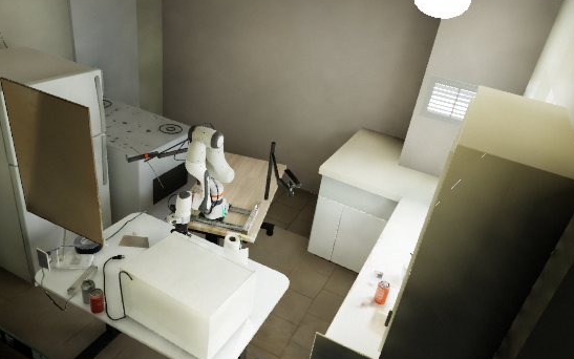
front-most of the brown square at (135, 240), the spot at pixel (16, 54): the brown square at (135, 240)
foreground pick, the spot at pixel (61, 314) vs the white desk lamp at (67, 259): the white desk lamp at (67, 259)
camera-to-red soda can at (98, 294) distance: 6.9 ft
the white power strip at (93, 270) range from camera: 7.8 ft
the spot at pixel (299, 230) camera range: 14.0 ft
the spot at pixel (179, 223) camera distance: 8.2 ft
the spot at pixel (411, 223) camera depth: 9.5 ft
